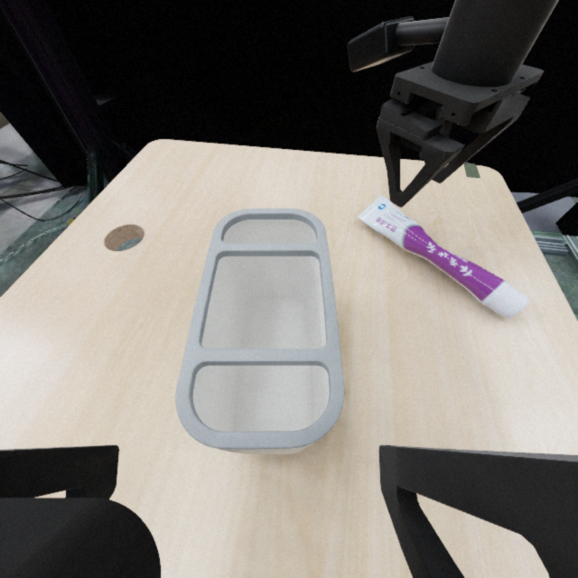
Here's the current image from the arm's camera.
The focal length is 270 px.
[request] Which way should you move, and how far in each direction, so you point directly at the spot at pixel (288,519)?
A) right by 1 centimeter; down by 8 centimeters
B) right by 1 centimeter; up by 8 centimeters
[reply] A) right by 1 centimeter; down by 8 centimeters
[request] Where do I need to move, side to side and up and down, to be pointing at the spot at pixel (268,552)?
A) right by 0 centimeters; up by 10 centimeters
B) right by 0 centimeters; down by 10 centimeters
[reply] B) right by 0 centimeters; down by 10 centimeters
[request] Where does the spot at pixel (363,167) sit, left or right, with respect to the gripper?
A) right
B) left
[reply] A) right
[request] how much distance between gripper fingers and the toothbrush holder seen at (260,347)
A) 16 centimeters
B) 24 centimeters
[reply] A) 16 centimeters
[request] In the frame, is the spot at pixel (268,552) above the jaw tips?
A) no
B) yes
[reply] A) no
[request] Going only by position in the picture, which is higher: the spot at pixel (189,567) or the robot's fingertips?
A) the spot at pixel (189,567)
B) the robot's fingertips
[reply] B) the robot's fingertips
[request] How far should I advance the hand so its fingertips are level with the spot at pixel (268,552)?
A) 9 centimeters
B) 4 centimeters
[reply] A) 9 centimeters
